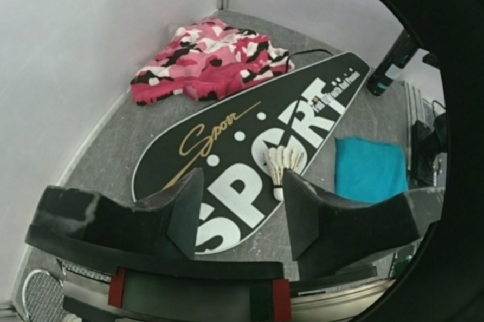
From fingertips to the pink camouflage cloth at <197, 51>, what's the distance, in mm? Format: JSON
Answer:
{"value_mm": 431}
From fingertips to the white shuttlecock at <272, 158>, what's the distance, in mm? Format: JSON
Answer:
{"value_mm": 183}
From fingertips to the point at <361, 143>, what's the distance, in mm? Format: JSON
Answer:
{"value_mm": 404}
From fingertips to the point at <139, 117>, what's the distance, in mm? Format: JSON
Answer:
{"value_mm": 377}
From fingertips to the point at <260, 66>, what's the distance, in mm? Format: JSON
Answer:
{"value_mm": 415}
